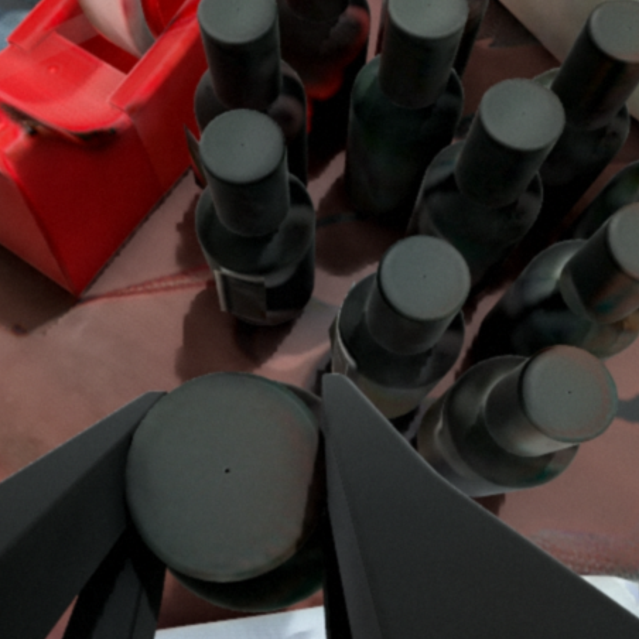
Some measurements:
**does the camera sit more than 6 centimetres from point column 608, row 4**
yes

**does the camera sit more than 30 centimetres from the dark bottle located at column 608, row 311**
no

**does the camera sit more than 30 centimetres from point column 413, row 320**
no

